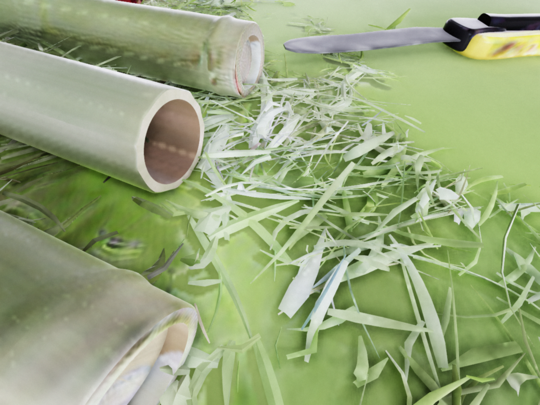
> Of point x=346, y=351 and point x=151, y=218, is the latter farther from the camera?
yes
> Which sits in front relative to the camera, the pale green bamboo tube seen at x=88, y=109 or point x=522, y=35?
Out of the pale green bamboo tube seen at x=88, y=109 and point x=522, y=35, closest to the camera is the pale green bamboo tube seen at x=88, y=109.
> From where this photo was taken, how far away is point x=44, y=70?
Relative to the camera, point x=44, y=70 sits at a depth of 8.7 centimeters.
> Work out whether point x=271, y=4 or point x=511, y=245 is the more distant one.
Of point x=271, y=4 and point x=511, y=245, the one farther from the camera is point x=271, y=4.
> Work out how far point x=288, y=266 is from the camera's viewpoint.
The depth at point x=288, y=266 is 8.3 centimeters.
